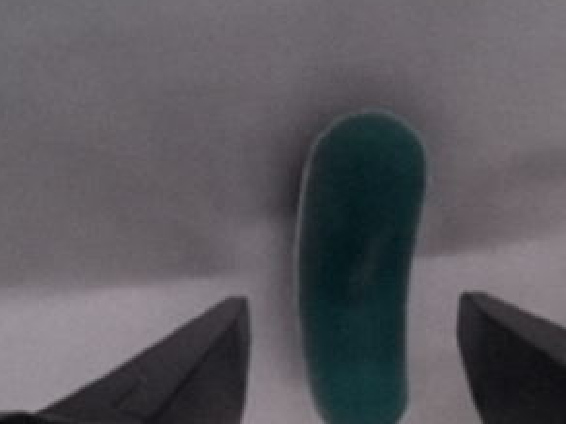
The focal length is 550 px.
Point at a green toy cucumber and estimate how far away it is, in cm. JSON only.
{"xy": [361, 295], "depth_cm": 10.2}
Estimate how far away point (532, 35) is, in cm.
10.8
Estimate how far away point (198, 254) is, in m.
0.12
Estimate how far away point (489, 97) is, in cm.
11.3
